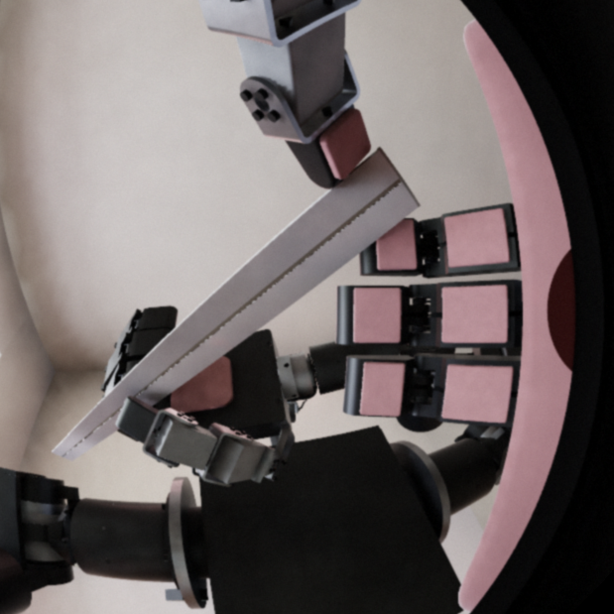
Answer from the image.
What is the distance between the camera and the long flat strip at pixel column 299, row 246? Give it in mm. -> 129 mm.
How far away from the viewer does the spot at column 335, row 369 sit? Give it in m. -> It's 0.279 m away.
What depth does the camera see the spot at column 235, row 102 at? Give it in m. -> Estimated at 1.078 m.
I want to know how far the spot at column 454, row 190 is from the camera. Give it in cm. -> Roughly 164.7 cm from the viewpoint.
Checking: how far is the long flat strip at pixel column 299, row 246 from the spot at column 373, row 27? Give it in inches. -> Around 64.0 in, point to point.
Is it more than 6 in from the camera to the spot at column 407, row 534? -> Yes
